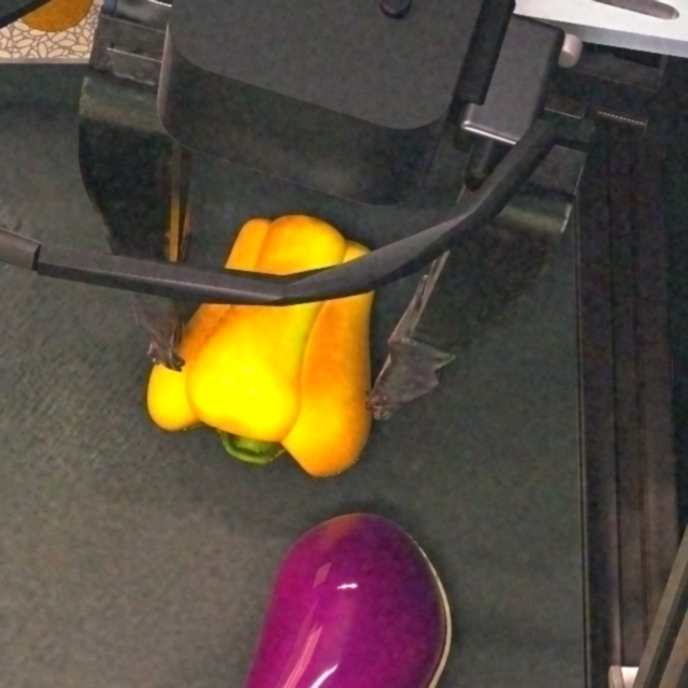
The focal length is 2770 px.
Query: Which is at less depth: point x=495, y=48 or point x=231, y=237? Reply in plain English.
Result: Point x=495, y=48 sits closer.
Query: distance from camera to point x=172, y=328? Reply in plain English.
Result: Roughly 589 mm from the viewpoint.
Query: How far into the scene is point x=536, y=202, counting from the camera? Reply in plain English.
Result: Estimated at 541 mm.
Query: How far is it from point x=364, y=618 over to point x=231, y=237? Reply in plain English.
Result: About 116 mm.
Query: Could you estimate how far point x=364, y=618 is from the camera? Reply in plain English.
Result: It's roughly 568 mm from the lens.
Query: Give me the range from the camera to point x=439, y=497. Reply in plain English.
Result: Roughly 618 mm.
Query: What depth does the camera see point x=155, y=416 at? Reply in plain English.
Result: The depth is 605 mm.
Query: How far would I have to move to get from point x=155, y=416 to point x=172, y=328 in a straight line? Reply in plain English.
Result: Straight line: 25 mm.
